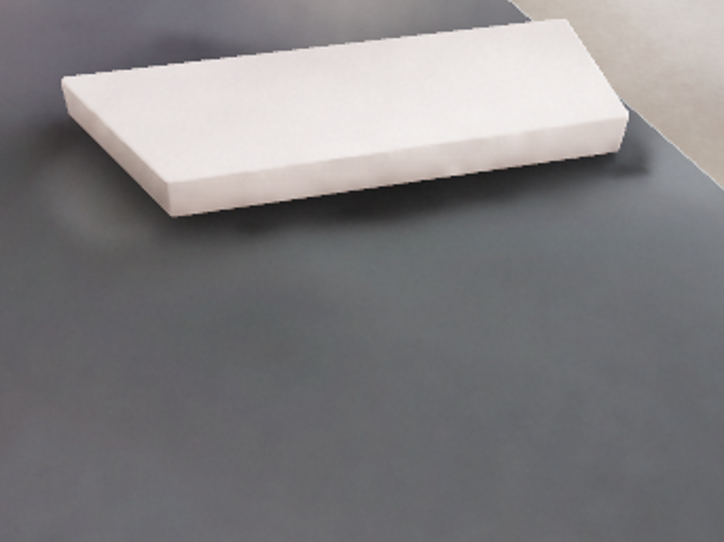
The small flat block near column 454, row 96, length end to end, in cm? 7.7
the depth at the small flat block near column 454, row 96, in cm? 13.4
